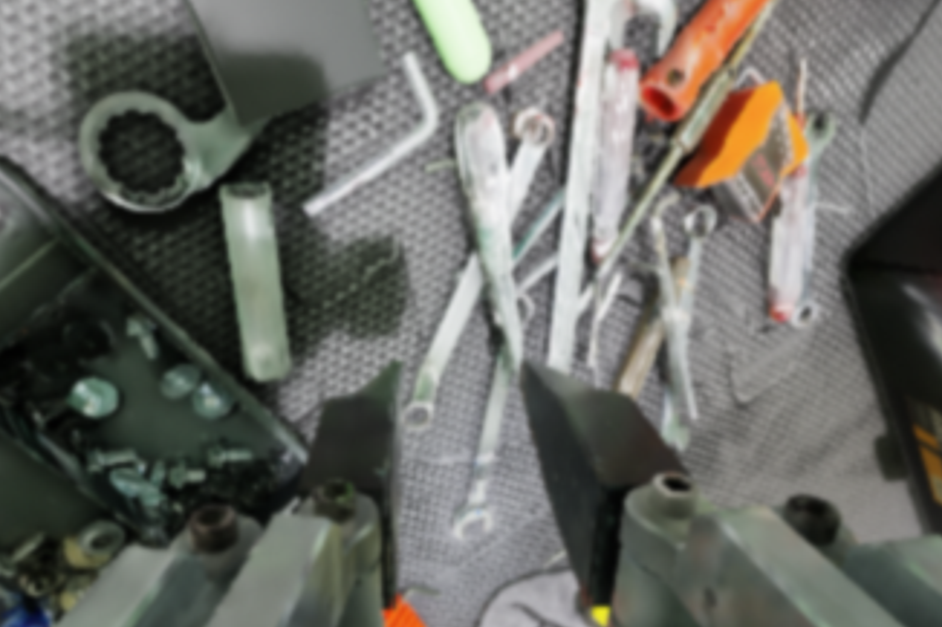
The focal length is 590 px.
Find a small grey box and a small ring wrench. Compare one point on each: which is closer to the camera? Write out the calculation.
Small grey box: pixel (278, 41), depth ~ 19.1 cm
Small ring wrench: pixel (434, 351), depth ~ 26.2 cm
Comparison: 19.1 < 26.2
Answer: small grey box
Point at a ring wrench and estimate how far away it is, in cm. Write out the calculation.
Pixel: (221, 148)
Opposite edges: (162, 207), (176, 110)
Size in pixels = sqrt((176 - 162)**2 + (207 - 110)**2) = 98 px
Physical size ~ 3.2 cm
Depth = focal length * physical size / size in pixels = 590 * 3.2 / 98 = 19.3 cm
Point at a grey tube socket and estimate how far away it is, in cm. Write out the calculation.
Pixel: (270, 359)
Opposite edges: (244, 185), (270, 381)
Size in pixels = sqrt((270 - 244)**2 + (381 - 185)**2) = 198 px
Physical size ~ 7.3 cm
Depth = focal length * physical size / size in pixels = 590 * 7.3 / 198 = 21.8 cm
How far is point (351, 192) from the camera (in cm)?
22.9
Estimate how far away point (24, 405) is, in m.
0.219
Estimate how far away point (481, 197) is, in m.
0.231
